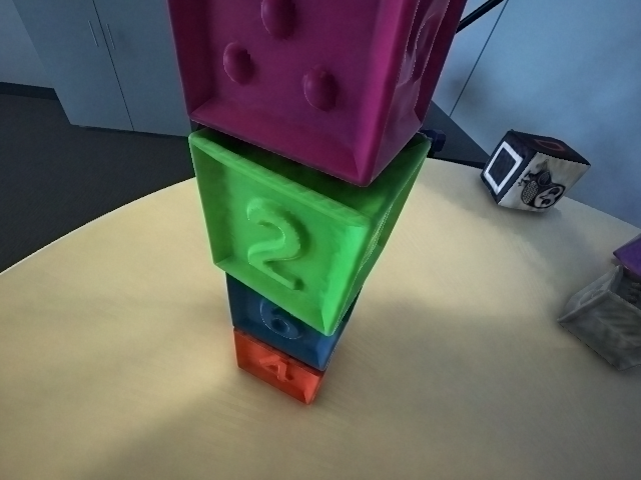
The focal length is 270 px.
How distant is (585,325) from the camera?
247mm

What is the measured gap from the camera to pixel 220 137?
76mm

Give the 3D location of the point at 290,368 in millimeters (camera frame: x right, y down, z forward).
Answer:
(-17, 75, 159)

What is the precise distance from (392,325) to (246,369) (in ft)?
0.393

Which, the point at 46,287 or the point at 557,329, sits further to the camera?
the point at 557,329

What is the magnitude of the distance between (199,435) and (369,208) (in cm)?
17.2

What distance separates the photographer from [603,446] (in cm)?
19.1

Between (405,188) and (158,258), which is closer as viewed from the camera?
(405,188)

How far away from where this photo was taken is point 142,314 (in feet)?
0.656

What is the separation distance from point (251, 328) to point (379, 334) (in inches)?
4.66

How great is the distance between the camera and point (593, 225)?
16.05 inches

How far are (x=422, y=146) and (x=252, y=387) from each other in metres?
0.174

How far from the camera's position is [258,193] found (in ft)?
0.247

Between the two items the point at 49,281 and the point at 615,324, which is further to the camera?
the point at 615,324

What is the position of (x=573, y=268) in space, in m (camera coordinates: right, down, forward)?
(0.302, 0.034, 0.327)

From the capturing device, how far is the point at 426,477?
6.37 inches

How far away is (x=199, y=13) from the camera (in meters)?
0.061
